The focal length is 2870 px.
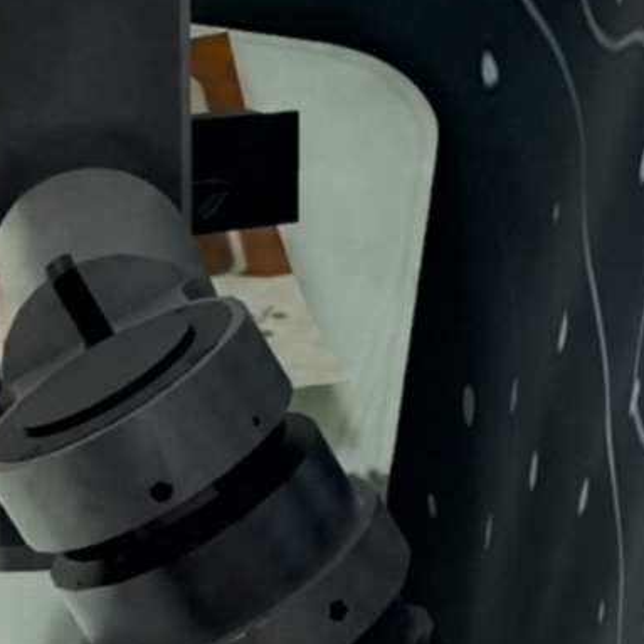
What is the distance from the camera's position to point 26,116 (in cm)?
59.0

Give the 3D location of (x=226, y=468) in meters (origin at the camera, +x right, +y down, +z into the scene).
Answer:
(-0.015, 0.023, 0.450)

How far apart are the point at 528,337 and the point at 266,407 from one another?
428 mm

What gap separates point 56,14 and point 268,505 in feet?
0.546

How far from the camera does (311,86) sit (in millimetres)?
940

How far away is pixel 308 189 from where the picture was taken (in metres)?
0.898

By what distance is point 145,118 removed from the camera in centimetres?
59.3

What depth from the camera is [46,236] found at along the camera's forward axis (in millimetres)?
526

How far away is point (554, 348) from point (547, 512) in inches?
2.09

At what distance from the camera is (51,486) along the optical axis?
45.0 centimetres

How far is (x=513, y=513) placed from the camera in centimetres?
84.8

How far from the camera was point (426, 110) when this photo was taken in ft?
3.076

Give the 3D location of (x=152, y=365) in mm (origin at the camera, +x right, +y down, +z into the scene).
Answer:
(-27, 7, 455)

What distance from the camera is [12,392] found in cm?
49.9

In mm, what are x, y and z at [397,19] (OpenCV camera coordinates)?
(25, -99, 943)
